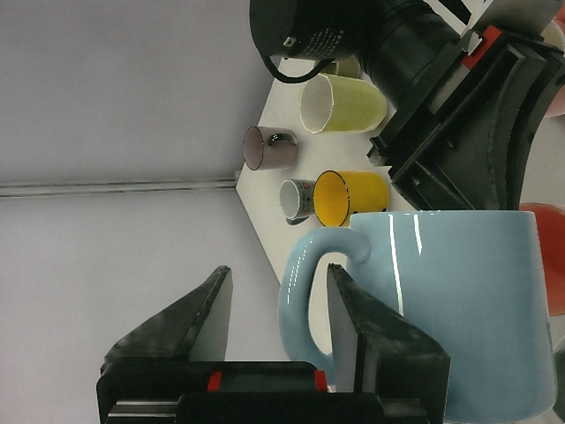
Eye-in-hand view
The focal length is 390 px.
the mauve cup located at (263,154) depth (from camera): 29.8 in
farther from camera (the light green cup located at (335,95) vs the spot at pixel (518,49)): the light green cup located at (335,95)
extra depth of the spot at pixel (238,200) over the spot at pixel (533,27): 36.0 in
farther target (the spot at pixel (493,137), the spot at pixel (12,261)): the spot at pixel (12,261)
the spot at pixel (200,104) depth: 36.1 in
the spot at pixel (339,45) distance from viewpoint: 9.6 in
